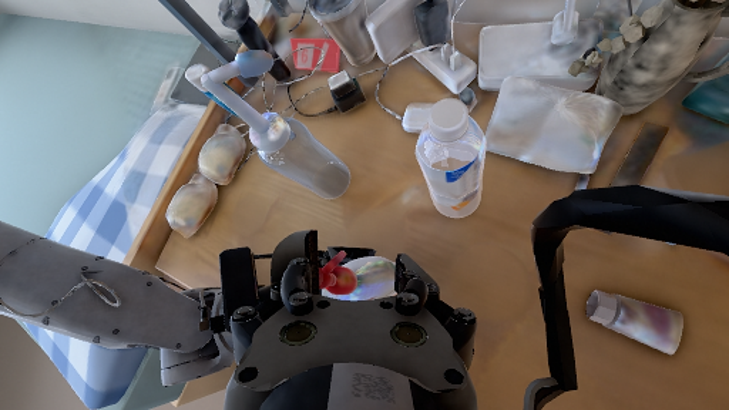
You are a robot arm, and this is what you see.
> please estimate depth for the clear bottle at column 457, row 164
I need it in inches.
~9.5 in
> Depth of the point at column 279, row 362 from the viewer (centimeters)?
~9.1 cm
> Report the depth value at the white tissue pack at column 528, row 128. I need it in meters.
~0.348 m
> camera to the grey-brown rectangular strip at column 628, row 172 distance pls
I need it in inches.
~13.7 in
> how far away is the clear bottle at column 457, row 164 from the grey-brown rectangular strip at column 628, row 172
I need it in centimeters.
~25.6 cm
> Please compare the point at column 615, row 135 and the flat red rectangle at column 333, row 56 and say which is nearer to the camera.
the point at column 615, row 135
